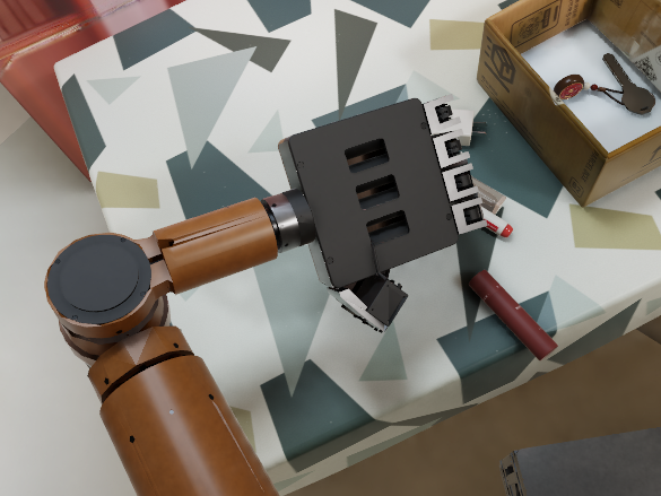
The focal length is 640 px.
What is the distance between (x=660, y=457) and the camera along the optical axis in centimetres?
66.1

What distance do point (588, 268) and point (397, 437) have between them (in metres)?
0.271

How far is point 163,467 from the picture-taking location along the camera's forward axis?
1.355 feet

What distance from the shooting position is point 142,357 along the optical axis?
450mm

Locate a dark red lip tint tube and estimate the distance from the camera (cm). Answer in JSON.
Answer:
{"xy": [537, 340], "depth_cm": 60.7}

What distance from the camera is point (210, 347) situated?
657 millimetres

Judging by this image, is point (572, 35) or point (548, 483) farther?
point (572, 35)

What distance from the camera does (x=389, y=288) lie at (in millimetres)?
506

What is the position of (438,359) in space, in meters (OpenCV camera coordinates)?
(0.106, 0.110, 0.632)

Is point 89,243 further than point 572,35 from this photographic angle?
No

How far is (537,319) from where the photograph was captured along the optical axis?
0.638m

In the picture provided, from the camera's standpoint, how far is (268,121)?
0.768 meters

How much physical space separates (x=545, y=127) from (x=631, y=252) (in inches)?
6.00

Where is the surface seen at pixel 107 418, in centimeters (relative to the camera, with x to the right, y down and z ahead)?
(-15.8, 12.1, 44.2)

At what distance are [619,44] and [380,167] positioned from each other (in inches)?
14.99

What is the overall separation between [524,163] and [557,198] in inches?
2.09

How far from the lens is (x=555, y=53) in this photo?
745 millimetres

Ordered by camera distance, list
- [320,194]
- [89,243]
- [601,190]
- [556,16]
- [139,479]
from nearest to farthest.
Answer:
[139,479] → [89,243] → [320,194] → [601,190] → [556,16]
